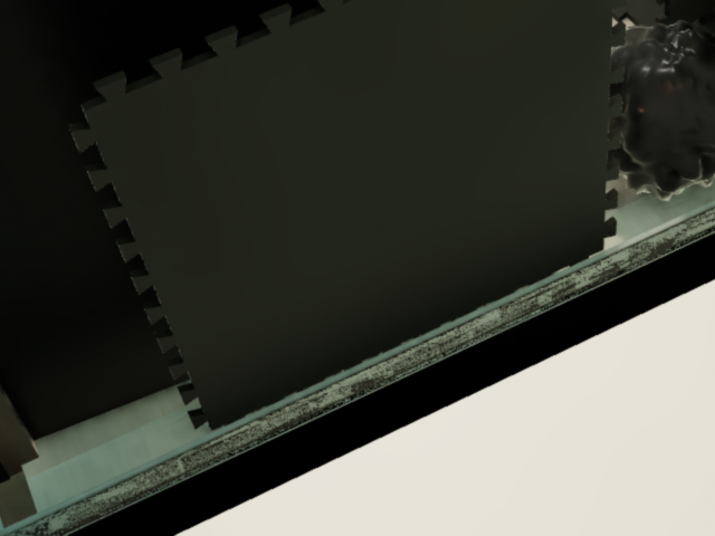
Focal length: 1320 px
1. quick check: point column 140, row 9 or point column 64, row 308 closer to cam?
Options: point column 140, row 9 | point column 64, row 308
point column 140, row 9
2. Compared with point column 459, row 332, is the foam mat at column 384, row 160 closer to the camera?
Options: Yes | No
Yes
3. How much is the distance from point column 140, row 9 to point column 235, row 22?
Options: 1.2 feet | 0.8 feet | 0.5 feet | 0.3 feet
0.3 feet
4. How far away does point column 87, row 256 sit from the point where this was shot?
Options: 1.4 feet | 9.3 feet | 2.6 feet | 5.0 feet
5.0 feet
